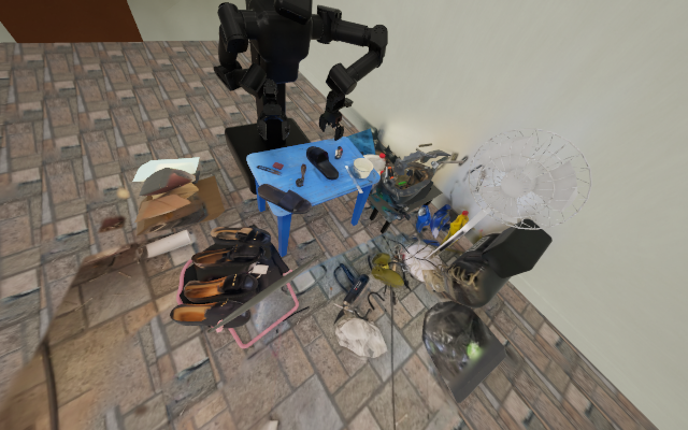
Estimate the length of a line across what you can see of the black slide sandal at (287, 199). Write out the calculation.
Actual span ≈ 28.8 cm
Edge pixels: (259, 185), (309, 210)
Span in pixels = sqrt((309 - 259)^2 + (210 - 185)^2) = 56 px
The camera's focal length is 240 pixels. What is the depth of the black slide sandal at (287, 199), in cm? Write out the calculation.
Distance from the camera = focal length * actual span / span in pixels = 240 * 28.8 / 56 = 123.4 cm
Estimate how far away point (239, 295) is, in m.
1.058
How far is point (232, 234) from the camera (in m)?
1.185
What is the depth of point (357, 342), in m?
1.326
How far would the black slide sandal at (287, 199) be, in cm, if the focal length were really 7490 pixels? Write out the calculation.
Distance from the camera = focal length * actual span / span in pixels = 7490 * 28.8 / 56 = 3852.0 cm
